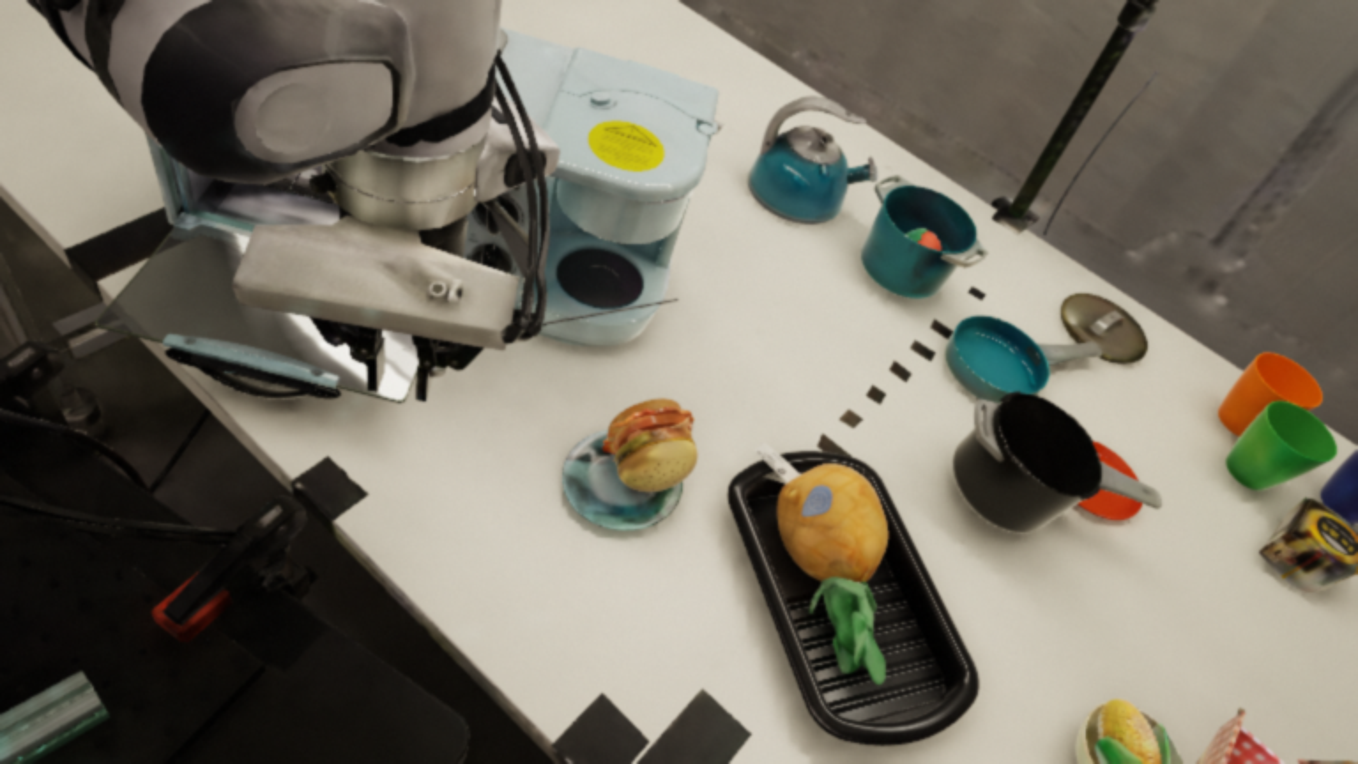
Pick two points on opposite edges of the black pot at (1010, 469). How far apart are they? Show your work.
True span: about 11.5 cm
Edge pixels: (1041, 398), (1062, 514)
Apparent span = sqrt((1062 - 1041)^2 + (514 - 398)^2) = 118 px
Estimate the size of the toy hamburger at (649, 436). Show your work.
True span: about 7.5 cm
Edge pixels: (632, 407), (678, 484)
Apparent span = sqrt((678 - 632)^2 + (484 - 407)^2) = 90 px
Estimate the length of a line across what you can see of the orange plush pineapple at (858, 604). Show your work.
True span: about 17.3 cm
Edge pixels: (813, 467), (883, 679)
Apparent span = sqrt((883 - 813)^2 + (679 - 467)^2) = 223 px
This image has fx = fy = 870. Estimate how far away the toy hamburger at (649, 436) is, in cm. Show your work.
Depth = focal length * true span / apparent span = 870 * 7.5 / 90 = 72.5 cm
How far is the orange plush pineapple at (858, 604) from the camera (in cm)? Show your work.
Depth = focal length * true span / apparent span = 870 * 17.3 / 223 = 67.5 cm
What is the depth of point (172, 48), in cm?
32.3
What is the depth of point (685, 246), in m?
0.979
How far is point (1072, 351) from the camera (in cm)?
99.3
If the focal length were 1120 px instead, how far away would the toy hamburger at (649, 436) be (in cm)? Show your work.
Depth = focal length * true span / apparent span = 1120 * 7.5 / 90 = 93.3 cm
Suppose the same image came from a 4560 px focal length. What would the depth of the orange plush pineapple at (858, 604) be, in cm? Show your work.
Depth = focal length * true span / apparent span = 4560 * 17.3 / 223 = 353.8 cm
